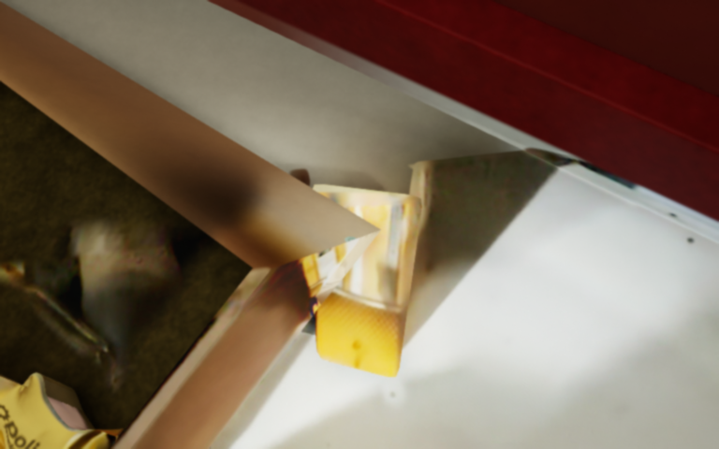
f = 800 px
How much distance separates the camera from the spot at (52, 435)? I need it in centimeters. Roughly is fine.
47 centimetres

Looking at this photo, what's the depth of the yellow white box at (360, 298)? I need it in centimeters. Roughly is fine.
59 centimetres

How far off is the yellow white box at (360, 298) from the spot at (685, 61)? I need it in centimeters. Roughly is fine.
29 centimetres

